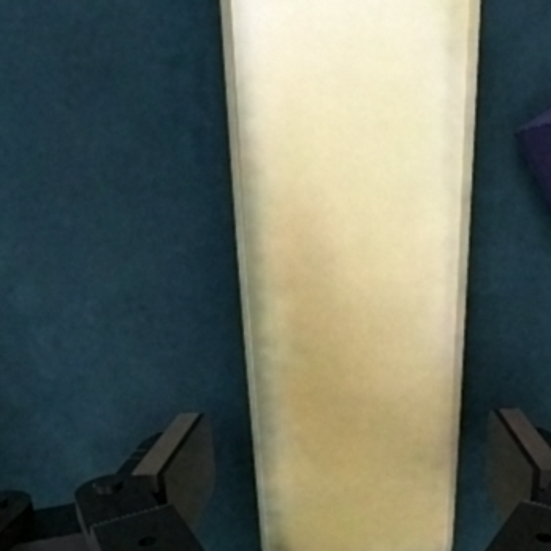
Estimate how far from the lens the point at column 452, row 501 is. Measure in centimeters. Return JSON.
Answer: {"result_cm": 14.5}
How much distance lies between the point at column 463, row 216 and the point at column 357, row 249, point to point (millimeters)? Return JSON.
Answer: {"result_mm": 25}
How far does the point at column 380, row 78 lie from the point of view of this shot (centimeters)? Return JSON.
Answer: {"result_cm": 13.2}
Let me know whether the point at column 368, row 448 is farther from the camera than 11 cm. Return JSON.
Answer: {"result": true}
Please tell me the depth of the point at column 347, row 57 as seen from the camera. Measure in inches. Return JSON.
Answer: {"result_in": 5.2}
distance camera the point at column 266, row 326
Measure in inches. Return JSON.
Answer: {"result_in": 5.7}
